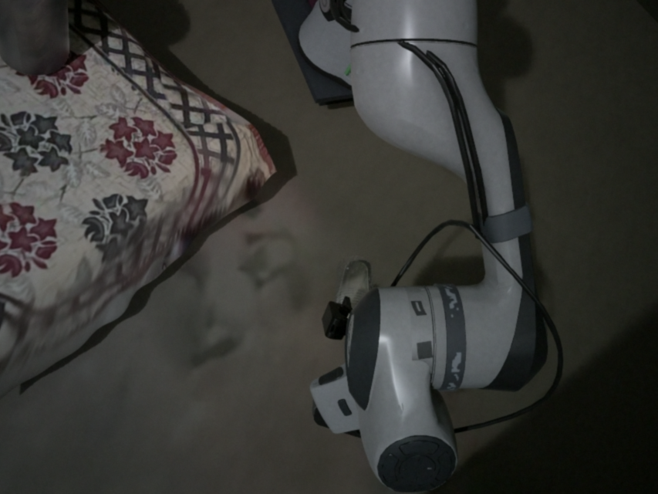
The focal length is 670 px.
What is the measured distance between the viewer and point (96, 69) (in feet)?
3.212

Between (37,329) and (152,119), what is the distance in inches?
13.05

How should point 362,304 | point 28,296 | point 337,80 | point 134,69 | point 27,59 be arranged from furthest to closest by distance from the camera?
1. point 337,80
2. point 134,69
3. point 27,59
4. point 28,296
5. point 362,304

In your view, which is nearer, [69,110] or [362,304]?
[362,304]

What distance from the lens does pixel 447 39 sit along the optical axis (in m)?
0.529

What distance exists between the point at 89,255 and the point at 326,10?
53.5cm

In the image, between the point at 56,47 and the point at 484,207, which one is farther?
the point at 56,47

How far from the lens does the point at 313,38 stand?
3.716ft

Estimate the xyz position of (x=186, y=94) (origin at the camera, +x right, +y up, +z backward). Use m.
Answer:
(-0.213, 0.228, -1.006)

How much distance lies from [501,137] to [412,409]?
244 millimetres

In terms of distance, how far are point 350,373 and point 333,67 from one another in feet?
2.262

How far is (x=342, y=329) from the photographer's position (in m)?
0.804

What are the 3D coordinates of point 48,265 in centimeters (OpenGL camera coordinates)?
(-34.6, -2.2, -83.7)

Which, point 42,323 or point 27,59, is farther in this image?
point 27,59

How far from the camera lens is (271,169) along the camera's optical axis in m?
1.040

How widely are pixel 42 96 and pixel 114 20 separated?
0.183 metres

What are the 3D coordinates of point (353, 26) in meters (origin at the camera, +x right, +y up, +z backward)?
(0.021, 0.184, -0.556)

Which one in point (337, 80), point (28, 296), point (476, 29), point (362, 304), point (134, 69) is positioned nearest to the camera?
point (476, 29)

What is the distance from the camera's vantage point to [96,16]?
1018 mm

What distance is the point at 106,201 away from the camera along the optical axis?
893 millimetres

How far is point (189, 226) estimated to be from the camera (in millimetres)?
996

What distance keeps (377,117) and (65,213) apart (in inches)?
19.68

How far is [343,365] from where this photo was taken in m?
0.730
